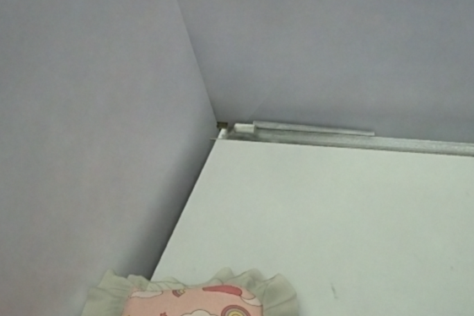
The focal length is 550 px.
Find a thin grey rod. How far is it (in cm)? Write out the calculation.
Location: (241, 128)
Opposite edges: (234, 127), (351, 129)
Apparent span = sqrt((351 - 234)**2 + (129 - 127)**2) = 117 px
True span ~ 15.3 cm
Distance = focal length * true span / apparent span = 550 * 15.3 / 117 = 71.9 cm
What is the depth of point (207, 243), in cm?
59.9
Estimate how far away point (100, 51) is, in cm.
50.3
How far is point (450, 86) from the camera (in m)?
0.610
